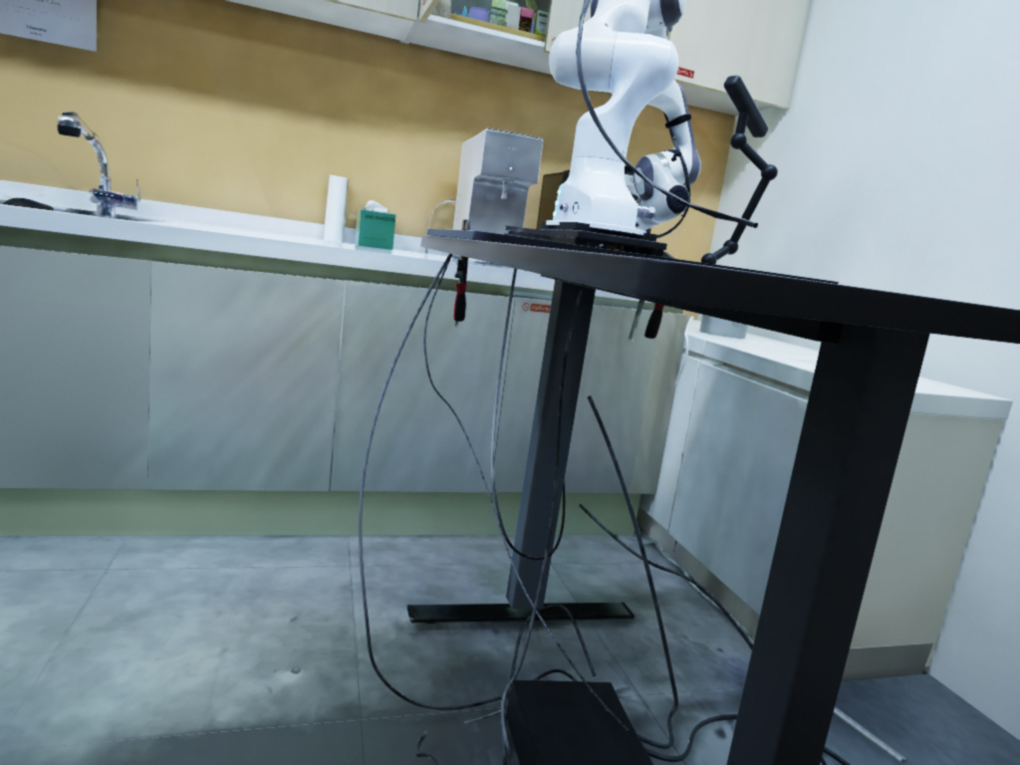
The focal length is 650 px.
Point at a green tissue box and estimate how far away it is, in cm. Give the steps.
Location: (377, 235)
Edge pixels: (355, 226), (394, 231)
Size in pixels = sqrt((394 - 355)**2 + (231 - 226)**2) = 39 px
Physical size ~ 13.3 cm
Distance = focal length * physical size / size in pixels = 650 * 13.3 / 39 = 221.7 cm
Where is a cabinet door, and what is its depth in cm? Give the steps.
Location: (215, 403)
Edge pixels: (242, 489), (248, 271)
Size in pixels = sqrt((248 - 242)**2 + (489 - 271)**2) = 218 px
Physical size ~ 59.4 cm
Distance = focal length * physical size / size in pixels = 650 * 59.4 / 218 = 177.1 cm
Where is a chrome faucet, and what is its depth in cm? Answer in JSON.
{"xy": [70, 120], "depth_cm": 166.3}
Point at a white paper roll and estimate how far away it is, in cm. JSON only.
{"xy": [339, 193], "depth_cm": 215.6}
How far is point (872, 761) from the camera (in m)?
1.304
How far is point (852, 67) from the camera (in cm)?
201.7
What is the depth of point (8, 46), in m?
1.887
